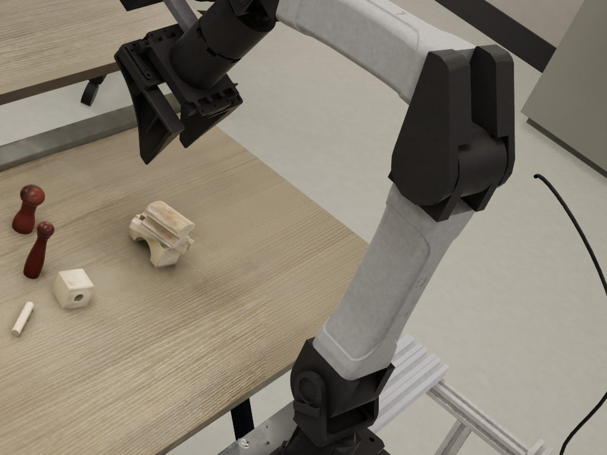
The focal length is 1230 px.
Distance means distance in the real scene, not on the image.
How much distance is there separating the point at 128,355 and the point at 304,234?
1.214ft

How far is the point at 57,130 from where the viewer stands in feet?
5.084

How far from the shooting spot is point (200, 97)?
48.20 inches

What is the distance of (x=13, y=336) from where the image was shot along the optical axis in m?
1.239

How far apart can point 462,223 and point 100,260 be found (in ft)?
1.609

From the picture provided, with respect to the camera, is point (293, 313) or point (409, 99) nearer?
point (409, 99)

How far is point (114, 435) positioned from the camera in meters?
1.186

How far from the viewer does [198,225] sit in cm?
150.6

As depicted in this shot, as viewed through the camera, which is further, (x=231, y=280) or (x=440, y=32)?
(x=231, y=280)

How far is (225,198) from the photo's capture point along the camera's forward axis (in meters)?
1.574

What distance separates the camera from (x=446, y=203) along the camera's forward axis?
3.299ft

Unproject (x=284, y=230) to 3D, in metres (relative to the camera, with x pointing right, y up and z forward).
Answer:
(-0.024, -0.004, 1.568)

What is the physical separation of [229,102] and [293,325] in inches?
11.85

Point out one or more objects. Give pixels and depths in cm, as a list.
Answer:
- light wooden cube (73, 282): 129.0 cm
- light wooden dowel (24, 316): 125.4 cm
- light wooden round topped block (172, 234): 138.5 cm

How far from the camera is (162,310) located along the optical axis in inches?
53.43

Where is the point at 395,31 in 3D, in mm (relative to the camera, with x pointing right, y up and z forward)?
(76, 163, 1025)

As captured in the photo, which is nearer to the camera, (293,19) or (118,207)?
(293,19)

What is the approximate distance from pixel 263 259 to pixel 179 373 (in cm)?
25.5
